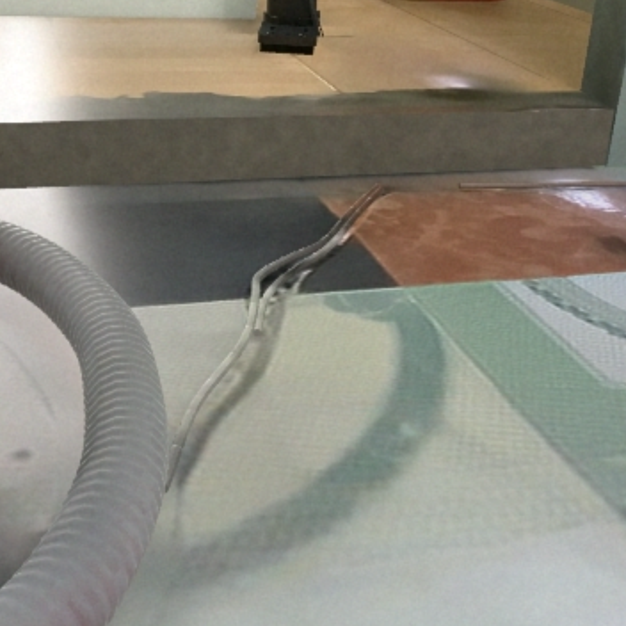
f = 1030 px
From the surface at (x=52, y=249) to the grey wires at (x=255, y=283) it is 143 mm.
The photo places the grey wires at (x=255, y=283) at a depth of 737 mm.
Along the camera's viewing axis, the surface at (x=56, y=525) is 429 mm out.
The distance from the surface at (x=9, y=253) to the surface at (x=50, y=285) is 60 mm.
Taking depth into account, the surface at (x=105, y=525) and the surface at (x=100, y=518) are 4 mm apart.
